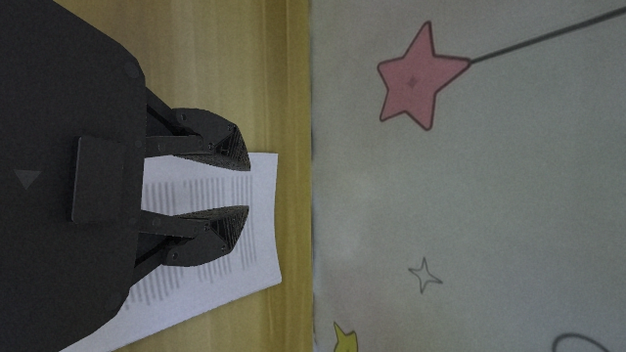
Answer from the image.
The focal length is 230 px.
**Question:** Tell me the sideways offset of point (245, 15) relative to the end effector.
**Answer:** 57 mm left

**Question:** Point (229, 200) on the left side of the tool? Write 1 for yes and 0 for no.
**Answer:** 1

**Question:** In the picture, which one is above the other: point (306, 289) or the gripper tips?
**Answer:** the gripper tips

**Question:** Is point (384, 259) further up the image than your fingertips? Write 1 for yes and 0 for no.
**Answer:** 0

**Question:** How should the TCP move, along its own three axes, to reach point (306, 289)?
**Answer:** 7 mm right, then 185 mm down, then 245 mm forward

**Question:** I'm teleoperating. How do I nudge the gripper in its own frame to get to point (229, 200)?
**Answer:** 77 mm left, then 15 mm down, then 110 mm forward

